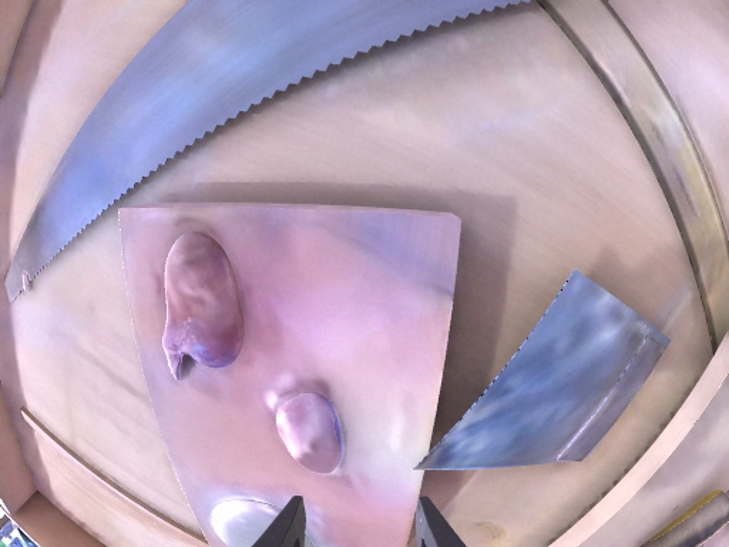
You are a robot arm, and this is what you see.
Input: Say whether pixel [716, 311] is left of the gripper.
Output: No
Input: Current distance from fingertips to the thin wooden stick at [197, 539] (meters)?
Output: 0.25 m
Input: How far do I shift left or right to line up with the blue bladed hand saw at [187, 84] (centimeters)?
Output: Left by 8 cm
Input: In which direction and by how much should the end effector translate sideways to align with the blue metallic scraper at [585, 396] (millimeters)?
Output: Right by 114 mm
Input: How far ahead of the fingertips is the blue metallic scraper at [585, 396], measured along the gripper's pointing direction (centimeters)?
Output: 5 cm
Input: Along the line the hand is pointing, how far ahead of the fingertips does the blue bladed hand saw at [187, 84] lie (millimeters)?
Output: 68 mm
